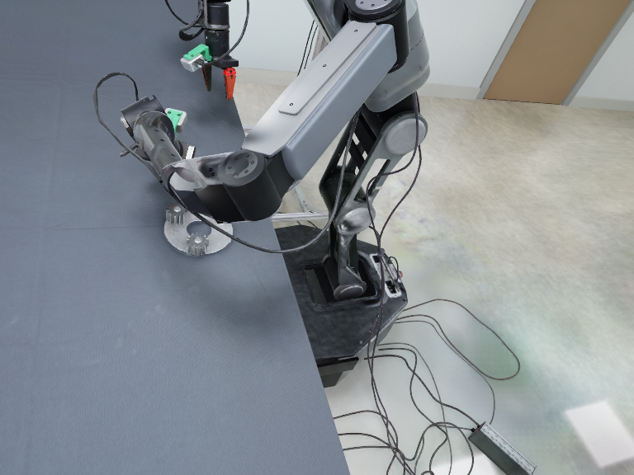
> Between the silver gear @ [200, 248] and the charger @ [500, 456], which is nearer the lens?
The silver gear.
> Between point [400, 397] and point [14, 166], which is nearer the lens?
Point [14, 166].
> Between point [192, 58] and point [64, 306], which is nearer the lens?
Point [64, 306].
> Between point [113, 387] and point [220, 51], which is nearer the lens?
Point [113, 387].
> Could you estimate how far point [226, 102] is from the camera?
51.8 inches.
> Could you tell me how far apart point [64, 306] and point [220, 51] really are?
26.1 inches.
